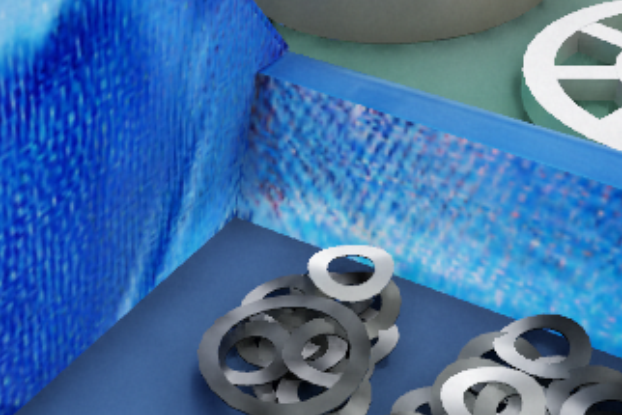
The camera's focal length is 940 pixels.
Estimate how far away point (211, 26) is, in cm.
15.1
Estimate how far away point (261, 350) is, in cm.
14.8
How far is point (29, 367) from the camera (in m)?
0.146
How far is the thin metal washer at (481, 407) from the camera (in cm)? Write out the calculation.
True span ≈ 1.4 cm
Opposite edges: (442, 407), (544, 407)
Apparent span = 544 - 442 = 102 px
Distance = focal length * true span / apparent span = 940 * 1.4 / 102 = 12.9 cm
